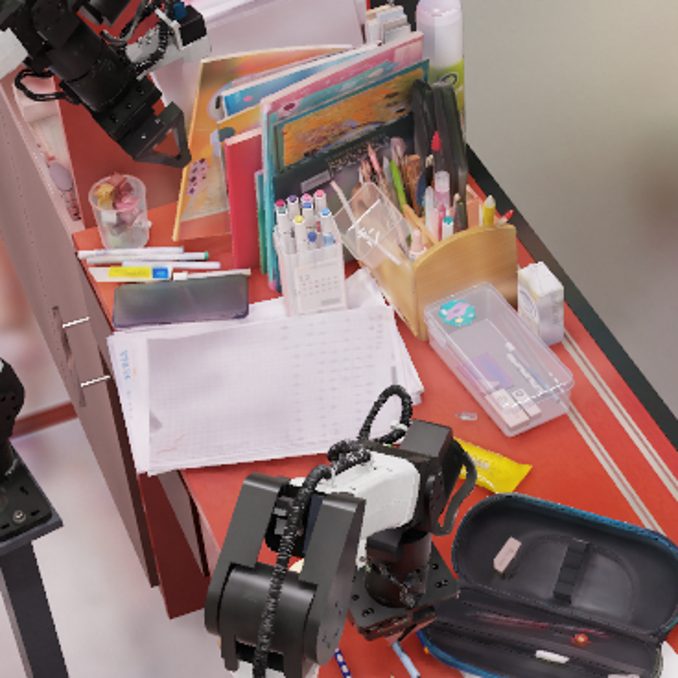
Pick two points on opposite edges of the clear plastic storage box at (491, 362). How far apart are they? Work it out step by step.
Real size ~ 9.4 cm
Endpoints: (464, 386), (532, 329)
Size in pixels = sqrt((532 - 464)**2 + (386 - 329)**2) = 89 px
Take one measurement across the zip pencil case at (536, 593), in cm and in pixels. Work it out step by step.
Real size ~ 21.4 cm
Endpoints: (453, 567), (666, 635)
Size in pixels = sqrt((666 - 453)**2 + (635 - 567)**2) = 224 px
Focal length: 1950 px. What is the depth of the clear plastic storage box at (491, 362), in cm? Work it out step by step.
Distance = focal length * real size / size in pixels = 1950 * 9.4 / 89 = 206.0 cm
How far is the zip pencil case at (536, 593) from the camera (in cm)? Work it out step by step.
Distance = focal length * real size / size in pixels = 1950 * 21.4 / 224 = 186.3 cm
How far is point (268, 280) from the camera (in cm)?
228.9
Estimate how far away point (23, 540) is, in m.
2.05
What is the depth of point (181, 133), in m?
1.94
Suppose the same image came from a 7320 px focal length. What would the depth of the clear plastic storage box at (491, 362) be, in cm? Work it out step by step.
Distance = focal length * real size / size in pixels = 7320 * 9.4 / 89 = 773.1 cm
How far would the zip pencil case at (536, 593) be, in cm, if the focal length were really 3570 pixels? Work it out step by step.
Distance = focal length * real size / size in pixels = 3570 * 21.4 / 224 = 341.1 cm
